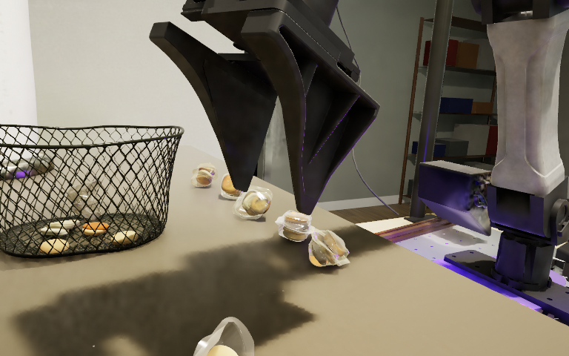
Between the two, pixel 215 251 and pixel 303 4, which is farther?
pixel 215 251

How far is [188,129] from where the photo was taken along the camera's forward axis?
1639 millimetres

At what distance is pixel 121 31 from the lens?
4.762ft

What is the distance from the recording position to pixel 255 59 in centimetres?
25.6

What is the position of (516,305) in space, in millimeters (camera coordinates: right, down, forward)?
(180, 100, 318)

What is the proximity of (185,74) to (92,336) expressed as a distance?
0.173m

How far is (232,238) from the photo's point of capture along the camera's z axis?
1.404 feet

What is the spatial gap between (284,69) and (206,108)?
9.3cm

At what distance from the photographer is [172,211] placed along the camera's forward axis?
1.663 feet

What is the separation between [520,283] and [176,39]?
503mm

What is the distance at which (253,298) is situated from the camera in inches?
12.12

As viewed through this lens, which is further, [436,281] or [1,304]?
[436,281]

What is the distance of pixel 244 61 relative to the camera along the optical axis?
0.865ft

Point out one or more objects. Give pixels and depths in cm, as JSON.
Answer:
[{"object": "black wire basket", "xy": [151, 233], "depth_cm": 42.2}, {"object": "wrapped snack", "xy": [328, 245], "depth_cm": 35.7}]

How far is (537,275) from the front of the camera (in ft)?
1.685

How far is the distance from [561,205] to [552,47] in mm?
181

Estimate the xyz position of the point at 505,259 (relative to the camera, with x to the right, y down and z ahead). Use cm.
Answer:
(28.7, 10.5, 53.1)
